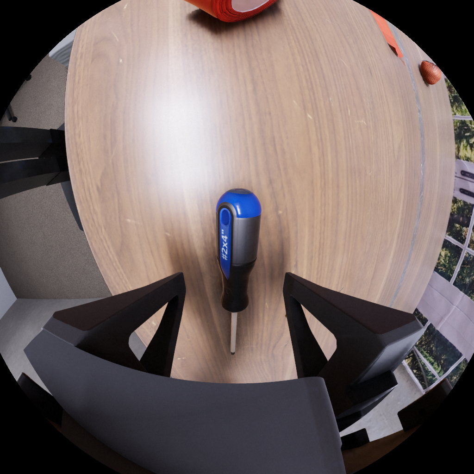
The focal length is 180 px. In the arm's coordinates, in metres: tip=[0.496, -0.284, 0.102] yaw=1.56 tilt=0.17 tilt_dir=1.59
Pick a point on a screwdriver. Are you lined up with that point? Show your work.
Screwdriver: pixel (238, 232)
Spot straight below the gripper: (227, 257)
Offset right in the picture ≈ 0.007 m
Offset up in the picture ≈ 0.021 m
Picture right, in the arm's axes = (cos(yaw), sin(yaw)) = (cos(1.56), sin(1.56)) = (0.011, 1.000)
Picture up, in the arm's axes = (-sin(yaw), cos(yaw)) = (-1.000, 0.011)
Move = offset right × picture right + offset up × picture up = 0.007 × (0.011, 1.000) + 0.021 × (-1.000, 0.011) = (-0.021, 0.007) m
Goal = tip + move = (0.496, -0.284) + (-0.021, 0.007) = (0.475, -0.277) m
Distance to move = √((-0.021)² + 0.007²) = 0.022 m
Lined up (within 0.02 m)? 0.022 ≥ 0.02, so no
